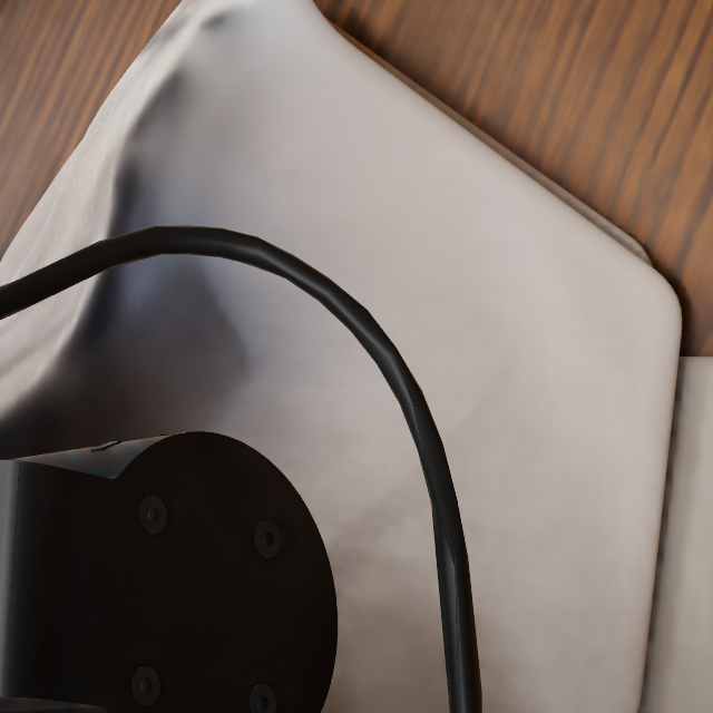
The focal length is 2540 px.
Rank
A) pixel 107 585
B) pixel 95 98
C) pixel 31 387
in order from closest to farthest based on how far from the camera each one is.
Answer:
pixel 107 585 < pixel 31 387 < pixel 95 98

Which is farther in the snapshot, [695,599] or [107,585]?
[695,599]

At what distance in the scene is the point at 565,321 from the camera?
2.080 ft

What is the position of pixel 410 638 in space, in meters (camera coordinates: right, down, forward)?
(0.013, 0.070, 0.627)

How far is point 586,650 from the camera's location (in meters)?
0.622

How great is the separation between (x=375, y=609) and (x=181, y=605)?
236 millimetres

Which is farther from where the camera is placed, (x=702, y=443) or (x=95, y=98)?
(x=95, y=98)

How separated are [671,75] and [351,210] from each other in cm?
9.9

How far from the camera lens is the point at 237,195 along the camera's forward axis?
2.047 feet

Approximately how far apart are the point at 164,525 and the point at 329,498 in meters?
0.236

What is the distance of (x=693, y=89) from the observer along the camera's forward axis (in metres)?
0.666

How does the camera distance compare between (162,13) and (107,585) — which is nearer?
(107,585)

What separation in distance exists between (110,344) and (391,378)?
0.647 feet

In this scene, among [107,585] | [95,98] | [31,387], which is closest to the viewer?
[107,585]

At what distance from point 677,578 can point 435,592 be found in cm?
6.0

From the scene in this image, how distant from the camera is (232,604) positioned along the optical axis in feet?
1.326

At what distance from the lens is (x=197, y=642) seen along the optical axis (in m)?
0.398

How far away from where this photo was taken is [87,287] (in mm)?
627

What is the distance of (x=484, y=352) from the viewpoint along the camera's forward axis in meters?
0.632

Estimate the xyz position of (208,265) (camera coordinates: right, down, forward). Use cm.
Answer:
(-3.6, -2.2, 62.2)

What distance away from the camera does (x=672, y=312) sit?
63.5 centimetres

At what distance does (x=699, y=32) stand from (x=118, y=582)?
33.0 centimetres

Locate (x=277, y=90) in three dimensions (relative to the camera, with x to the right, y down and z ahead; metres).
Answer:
(-0.020, -0.067, 0.638)
